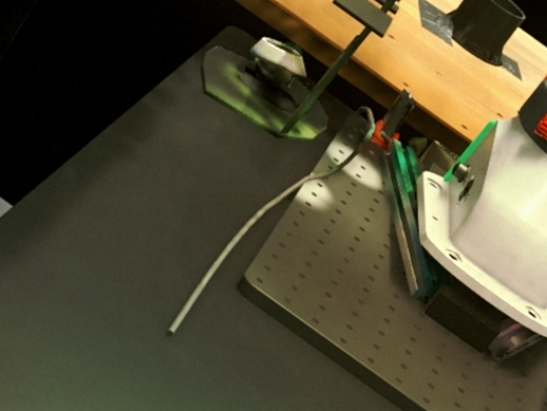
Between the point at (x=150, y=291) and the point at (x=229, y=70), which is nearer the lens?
the point at (x=150, y=291)
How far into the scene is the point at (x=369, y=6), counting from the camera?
1.40 metres
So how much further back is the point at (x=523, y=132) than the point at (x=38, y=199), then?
0.23 metres
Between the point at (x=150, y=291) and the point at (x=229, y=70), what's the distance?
0.45 metres
